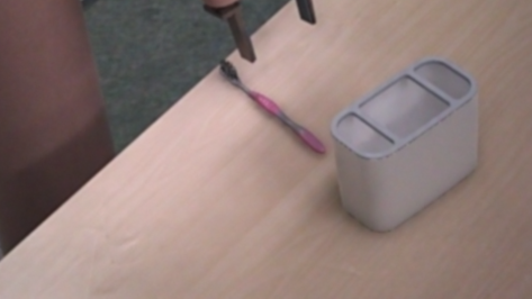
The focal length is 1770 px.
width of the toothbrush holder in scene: 17 cm.
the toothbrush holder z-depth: 183 cm.
